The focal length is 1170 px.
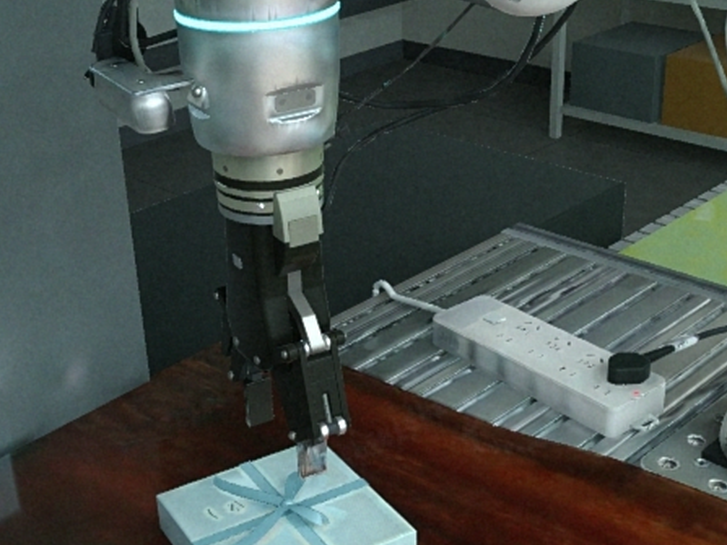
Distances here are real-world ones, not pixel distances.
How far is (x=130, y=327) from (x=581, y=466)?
0.436 m

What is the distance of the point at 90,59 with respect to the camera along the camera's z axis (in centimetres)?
99.5

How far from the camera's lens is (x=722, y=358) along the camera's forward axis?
1161 mm

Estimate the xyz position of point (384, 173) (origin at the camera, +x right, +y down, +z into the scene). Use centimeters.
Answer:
(3.3, -15.4, 181.9)

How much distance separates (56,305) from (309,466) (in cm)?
35.0

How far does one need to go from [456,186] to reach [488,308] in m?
0.580

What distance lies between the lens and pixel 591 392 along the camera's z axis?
1.051 meters

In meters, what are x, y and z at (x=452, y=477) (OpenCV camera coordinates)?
(0.075, 0.172, 0.992)

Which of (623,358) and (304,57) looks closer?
(304,57)

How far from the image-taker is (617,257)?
1.377 meters

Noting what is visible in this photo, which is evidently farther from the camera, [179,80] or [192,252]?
[192,252]

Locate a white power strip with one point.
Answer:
(537, 352)

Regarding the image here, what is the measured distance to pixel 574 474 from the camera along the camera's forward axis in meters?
0.978

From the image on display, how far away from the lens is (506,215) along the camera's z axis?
1.652 meters

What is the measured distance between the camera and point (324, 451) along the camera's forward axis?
0.802 meters

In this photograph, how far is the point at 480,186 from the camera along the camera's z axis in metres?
1.756

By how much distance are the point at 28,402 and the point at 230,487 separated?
0.234 m
